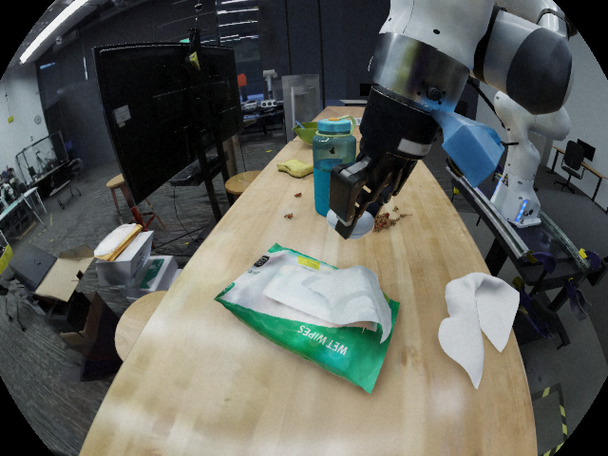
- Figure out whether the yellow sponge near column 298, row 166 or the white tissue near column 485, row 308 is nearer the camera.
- The white tissue.
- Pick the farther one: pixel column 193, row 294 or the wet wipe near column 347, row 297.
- Pixel column 193, row 294.
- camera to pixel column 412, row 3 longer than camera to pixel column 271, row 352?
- No.
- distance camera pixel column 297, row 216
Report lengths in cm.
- About 54 cm.
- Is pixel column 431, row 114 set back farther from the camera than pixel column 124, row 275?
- No.
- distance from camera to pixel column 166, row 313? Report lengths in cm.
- About 32 cm.
